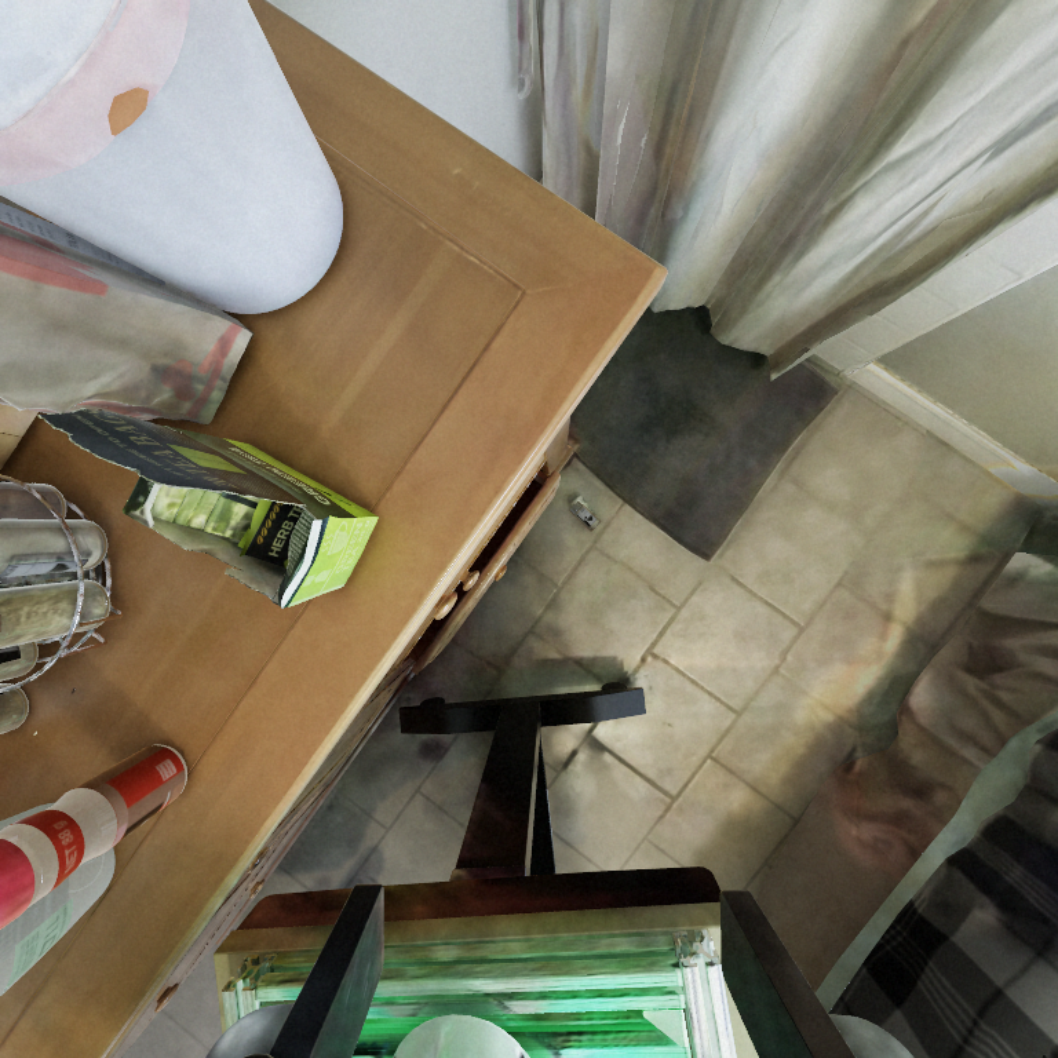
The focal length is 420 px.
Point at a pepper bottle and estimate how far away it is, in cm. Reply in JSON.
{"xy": [83, 836], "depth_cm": 28.9}
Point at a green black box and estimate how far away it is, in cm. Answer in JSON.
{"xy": [226, 482], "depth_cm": 22.8}
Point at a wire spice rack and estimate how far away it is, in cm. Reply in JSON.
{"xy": [97, 573], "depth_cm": 37.3}
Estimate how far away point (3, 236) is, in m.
0.234
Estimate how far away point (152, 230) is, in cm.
25.5
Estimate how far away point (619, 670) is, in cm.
122.6
